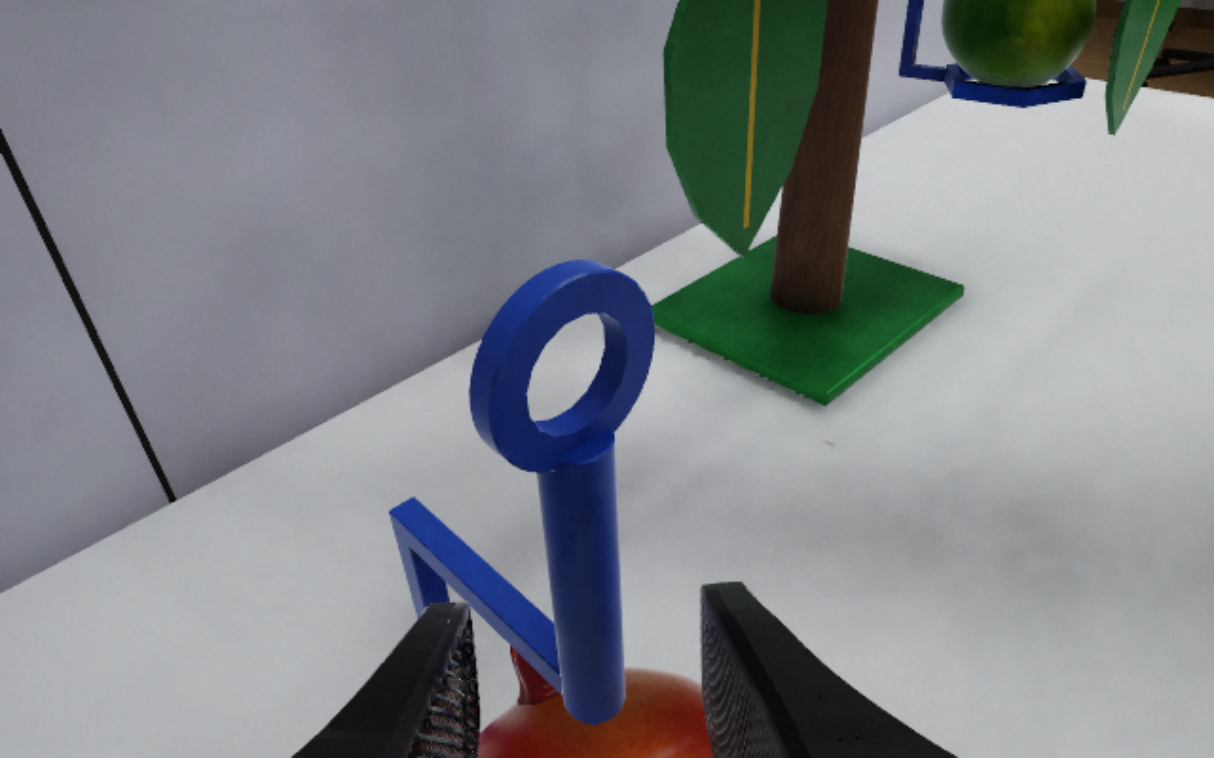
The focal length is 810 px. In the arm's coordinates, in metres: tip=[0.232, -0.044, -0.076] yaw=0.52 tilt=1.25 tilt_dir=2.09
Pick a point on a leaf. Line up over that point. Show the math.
Leaf: pixel (735, 78)
Spot straight below the gripper: (592, 695)
Error right in the picture ~ 0.054 m
Error up in the picture ~ 0.183 m
Picture right, in the arm's axes = (cos(yaw), sin(yaw)) = (cos(0.52), sin(0.52)) = (0.868, 0.497)
Picture up, in the arm's axes = (-sin(yaw), cos(yaw)) = (-0.497, 0.868)
Move = error right * picture right + error up * picture up = 0.054 * (0.868, 0.497) + 0.183 * (-0.497, 0.868) = (-0.044, 0.186) m
New position = tip + move = (0.232, -0.044) + (-0.044, 0.186) = (0.188, 0.142) m
Length of the move = sqrt((-0.044)**2 + 0.186**2) = 0.191 m
Lined up already (within 0.02 m)? 0.191 >= 0.02, so no
